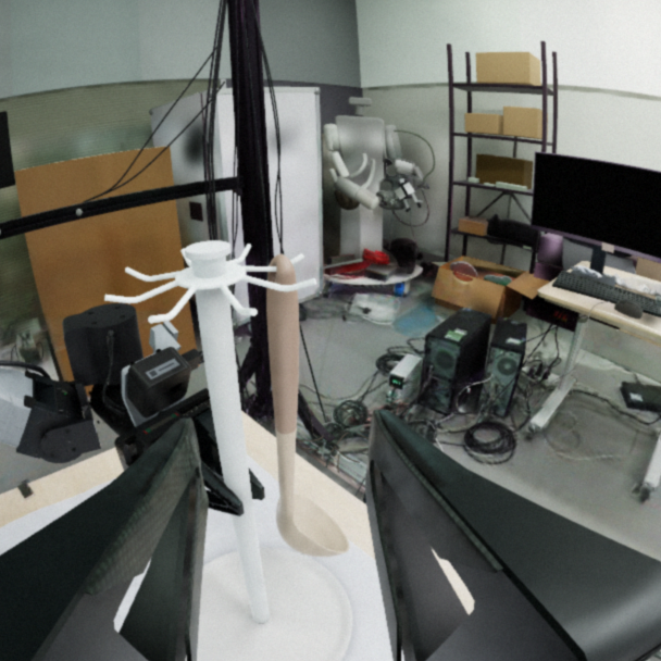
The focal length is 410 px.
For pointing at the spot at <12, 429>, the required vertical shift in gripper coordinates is down.
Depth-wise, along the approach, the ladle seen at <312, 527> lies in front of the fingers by 16.4 cm.
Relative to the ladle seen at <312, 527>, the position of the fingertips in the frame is higher.
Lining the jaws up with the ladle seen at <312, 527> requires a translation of 4.0 cm to the right and 29.6 cm down.
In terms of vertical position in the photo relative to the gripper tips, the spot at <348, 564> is further down.
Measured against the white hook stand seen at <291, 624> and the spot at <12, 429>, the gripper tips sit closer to the spot at <12, 429>.
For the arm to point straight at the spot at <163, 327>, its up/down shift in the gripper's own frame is 8.5 cm down.
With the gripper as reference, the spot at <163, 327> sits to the left.
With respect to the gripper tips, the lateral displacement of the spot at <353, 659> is 8.3 cm to the right.
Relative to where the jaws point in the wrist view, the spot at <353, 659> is 42.1 cm down.
